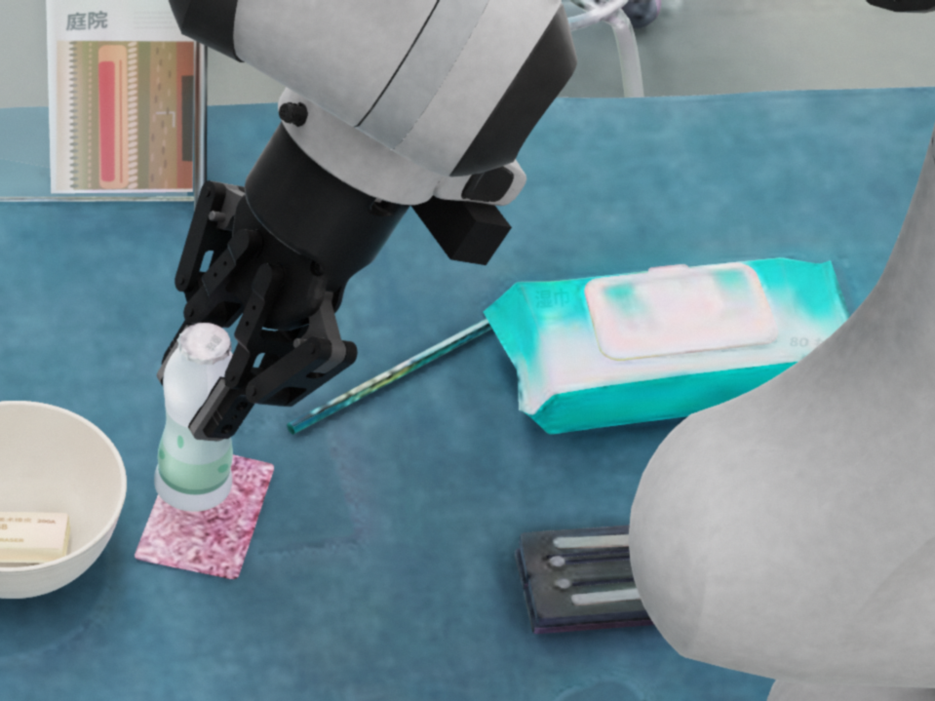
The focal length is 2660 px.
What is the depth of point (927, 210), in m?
0.886
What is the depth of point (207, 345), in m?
1.342
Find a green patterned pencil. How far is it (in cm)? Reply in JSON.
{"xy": [388, 377], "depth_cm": 151.5}
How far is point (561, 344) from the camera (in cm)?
149.5
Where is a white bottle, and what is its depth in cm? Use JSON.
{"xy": [210, 481], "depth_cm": 140.0}
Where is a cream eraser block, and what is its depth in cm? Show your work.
Position in the image: (26, 543)
Edges: (26, 562), (27, 511)
Size in pixels = √((27 − 26)² + (562 − 511)²) = 51 px
Real size ≈ 2.7 cm
Distance = focal length × real size / size in pixels = 2660 × 2.7 / 51 = 140.8 cm
